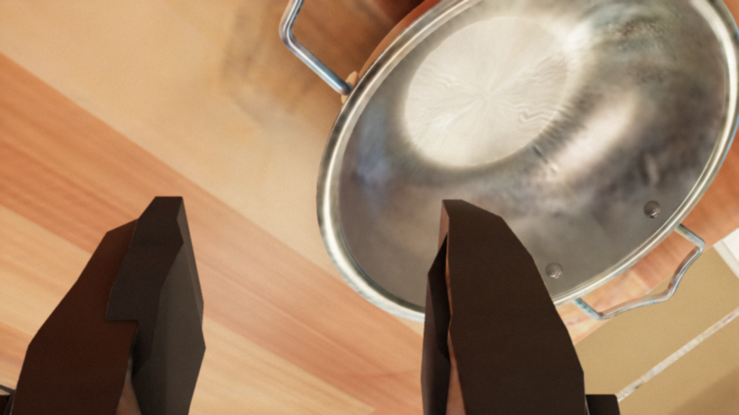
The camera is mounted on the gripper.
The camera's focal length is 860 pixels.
the point at x=81, y=127 camera range	18 centimeters
depth to the point at x=418, y=235	21 centimeters
the point at x=193, y=137 range from camera	19 centimeters
the point at x=604, y=38 distance to camera	20 centimeters
distance from camera to the point at x=307, y=408	26 centimeters
